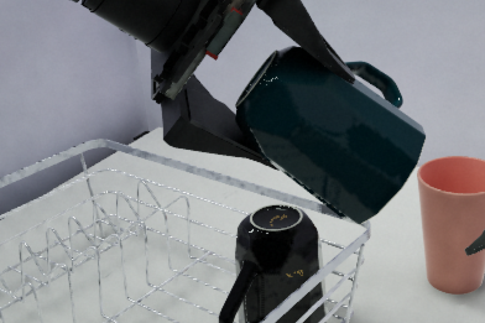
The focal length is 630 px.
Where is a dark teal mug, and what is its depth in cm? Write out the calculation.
Location: (373, 163)
Endpoints: (261, 66), (408, 180)
Apparent span = sqrt((408 - 261)^2 + (180 - 66)^2) = 186 px
True span: about 11.8 cm
Depth = focal length * true span / apparent span = 630 * 11.8 / 186 = 40.0 cm
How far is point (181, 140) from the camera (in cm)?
40.6
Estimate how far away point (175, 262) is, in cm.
74.5
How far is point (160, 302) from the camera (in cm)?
67.9
